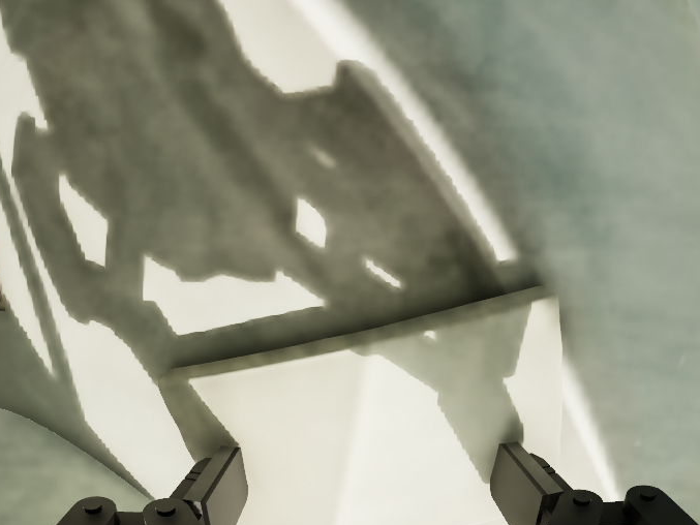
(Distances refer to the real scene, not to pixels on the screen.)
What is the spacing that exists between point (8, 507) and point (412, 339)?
156 mm

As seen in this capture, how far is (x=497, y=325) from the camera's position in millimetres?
103

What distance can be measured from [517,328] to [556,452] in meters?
0.056

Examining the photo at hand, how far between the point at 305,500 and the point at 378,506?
2.6 centimetres

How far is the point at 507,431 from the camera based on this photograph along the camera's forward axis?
11.0 cm

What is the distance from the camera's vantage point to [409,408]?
0.353 feet

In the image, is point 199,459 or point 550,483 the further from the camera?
point 199,459

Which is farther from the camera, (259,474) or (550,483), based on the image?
(259,474)

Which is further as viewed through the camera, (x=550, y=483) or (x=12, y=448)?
(x=12, y=448)

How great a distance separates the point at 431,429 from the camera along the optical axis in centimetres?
10.9

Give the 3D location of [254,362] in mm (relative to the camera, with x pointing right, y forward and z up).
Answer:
(-28, 108, -29)

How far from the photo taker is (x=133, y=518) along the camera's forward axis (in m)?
0.070

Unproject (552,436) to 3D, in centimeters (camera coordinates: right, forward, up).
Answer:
(7.1, 11.1, -6.0)

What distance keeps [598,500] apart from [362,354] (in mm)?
76

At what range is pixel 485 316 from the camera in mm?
102

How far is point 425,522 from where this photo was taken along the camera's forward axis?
117 millimetres

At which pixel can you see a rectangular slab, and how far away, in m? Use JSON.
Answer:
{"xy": [362, 415], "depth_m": 0.108}

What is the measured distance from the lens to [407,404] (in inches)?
4.23
